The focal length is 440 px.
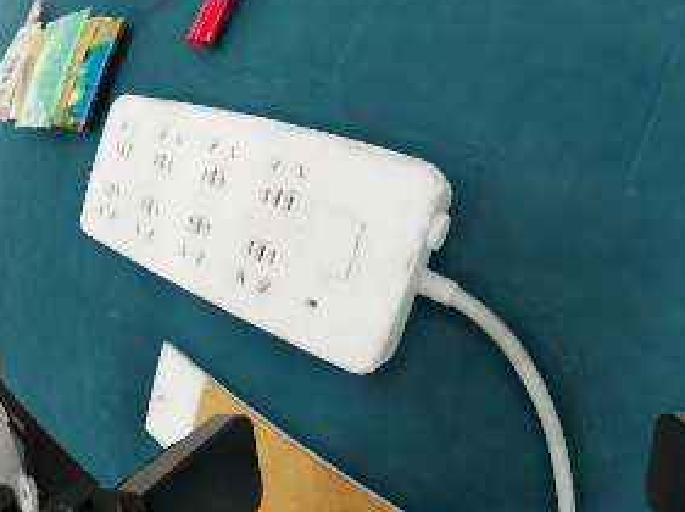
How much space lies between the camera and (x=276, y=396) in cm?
22.6

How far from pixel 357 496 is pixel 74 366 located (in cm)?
26.1

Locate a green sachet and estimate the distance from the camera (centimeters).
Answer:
(69, 25), 29.5 centimeters

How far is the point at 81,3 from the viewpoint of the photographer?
34.5 cm

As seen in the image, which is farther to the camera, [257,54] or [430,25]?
[257,54]

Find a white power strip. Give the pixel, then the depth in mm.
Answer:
[184, 215], 220 mm

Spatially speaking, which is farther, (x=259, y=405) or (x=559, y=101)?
(x=259, y=405)

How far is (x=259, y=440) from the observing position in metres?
0.225

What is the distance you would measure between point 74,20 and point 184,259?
261 mm

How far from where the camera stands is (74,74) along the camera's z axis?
28.5cm

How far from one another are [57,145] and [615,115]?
409 mm

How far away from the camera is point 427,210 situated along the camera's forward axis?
0.166m

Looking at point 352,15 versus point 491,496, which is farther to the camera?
point 352,15

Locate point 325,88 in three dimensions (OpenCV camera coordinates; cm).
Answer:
(-1.2, -8.6, 21.9)

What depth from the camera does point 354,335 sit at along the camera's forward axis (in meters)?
0.177

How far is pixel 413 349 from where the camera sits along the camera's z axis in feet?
0.639

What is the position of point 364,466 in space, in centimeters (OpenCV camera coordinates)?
(0.8, 10.5, 20.4)

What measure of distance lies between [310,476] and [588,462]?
14.0 cm

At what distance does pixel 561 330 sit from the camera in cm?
16.7
